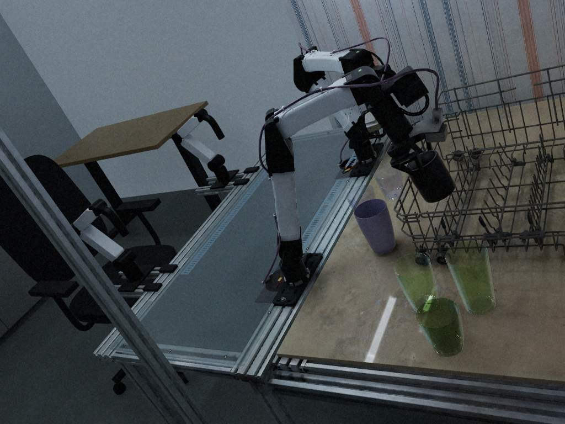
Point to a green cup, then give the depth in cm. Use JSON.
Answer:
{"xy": [420, 274], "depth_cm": 107.4}

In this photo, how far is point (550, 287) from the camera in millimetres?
1063

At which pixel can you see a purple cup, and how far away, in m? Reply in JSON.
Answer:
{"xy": [375, 209], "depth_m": 1.380}

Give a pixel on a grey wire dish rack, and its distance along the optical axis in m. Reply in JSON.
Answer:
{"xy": [449, 239], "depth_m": 1.187}

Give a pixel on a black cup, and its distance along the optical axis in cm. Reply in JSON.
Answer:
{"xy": [428, 188], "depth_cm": 120.9}

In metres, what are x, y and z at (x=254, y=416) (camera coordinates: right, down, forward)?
(-0.114, 0.818, 2.094)

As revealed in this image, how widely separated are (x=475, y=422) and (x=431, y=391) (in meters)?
0.094

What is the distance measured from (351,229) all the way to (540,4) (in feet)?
3.000

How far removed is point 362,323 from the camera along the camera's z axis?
1190mm

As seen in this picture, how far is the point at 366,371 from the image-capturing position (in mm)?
1088

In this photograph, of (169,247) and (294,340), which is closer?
(294,340)

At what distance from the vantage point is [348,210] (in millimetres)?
1621

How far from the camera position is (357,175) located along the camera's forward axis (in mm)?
1772

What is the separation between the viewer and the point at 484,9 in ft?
5.519

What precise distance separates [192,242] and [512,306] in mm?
1122

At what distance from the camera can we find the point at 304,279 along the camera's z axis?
1386 mm

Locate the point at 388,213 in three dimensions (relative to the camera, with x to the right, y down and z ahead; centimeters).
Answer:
(26.7, 0.5, 132.1)

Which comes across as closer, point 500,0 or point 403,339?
point 403,339

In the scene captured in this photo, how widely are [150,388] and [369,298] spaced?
2.513 ft

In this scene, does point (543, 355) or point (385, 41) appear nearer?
point (543, 355)

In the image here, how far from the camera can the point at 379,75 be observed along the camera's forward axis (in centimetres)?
151.9
